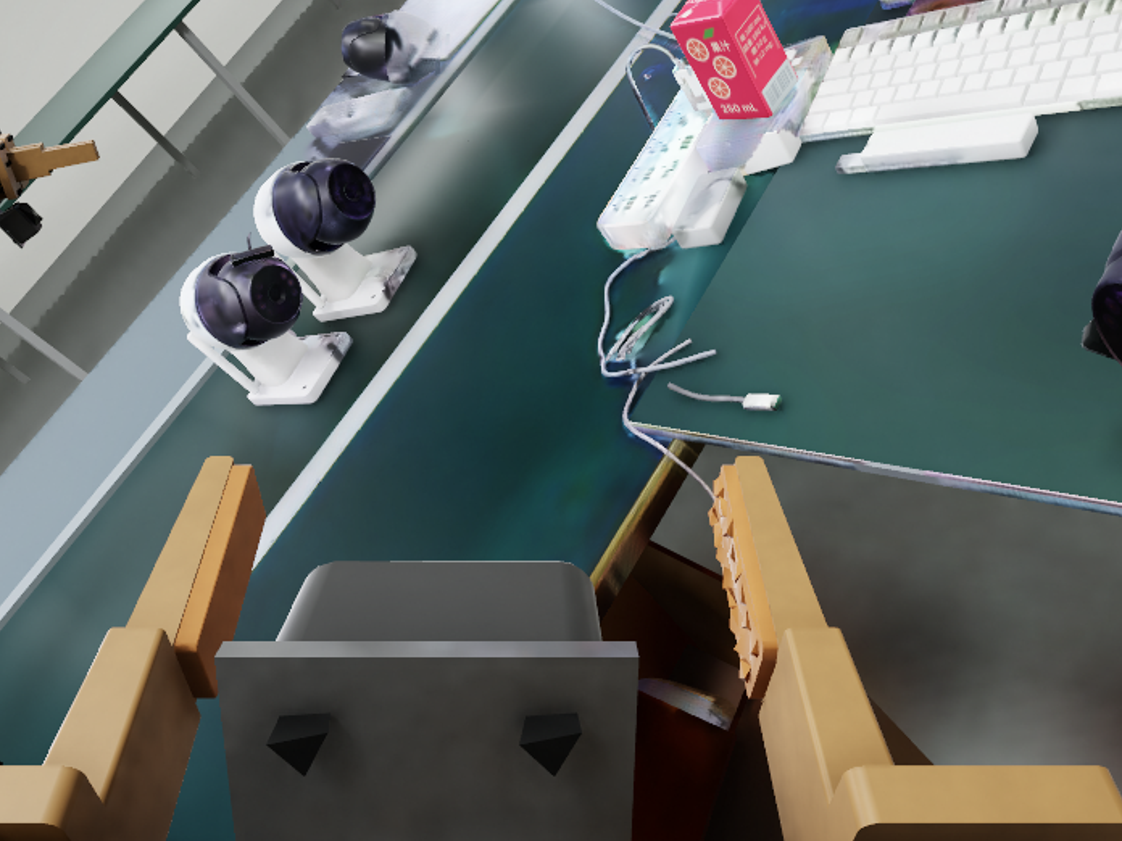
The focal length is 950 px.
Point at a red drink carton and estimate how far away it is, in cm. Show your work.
Location: (758, 66)
Edges: (695, 72), (775, 32)
Span in the image = √((775 − 695)² + (72 − 32)²) = 89 px
True span ≈ 7.7 cm
Depth = focal length × true span / span in the image = 950 × 7.7 / 89 = 82.2 cm
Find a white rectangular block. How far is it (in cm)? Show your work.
Location: (1011, 145)
Edges: (839, 158), (1036, 134)
Span in the image = √((1036 − 839)² + (158 − 134)²) = 198 px
True span ≈ 15.8 cm
Depth = focal length × true span / span in the image = 950 × 15.8 / 198 = 75.8 cm
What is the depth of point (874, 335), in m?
0.700
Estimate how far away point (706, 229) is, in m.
0.877
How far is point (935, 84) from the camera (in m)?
0.803
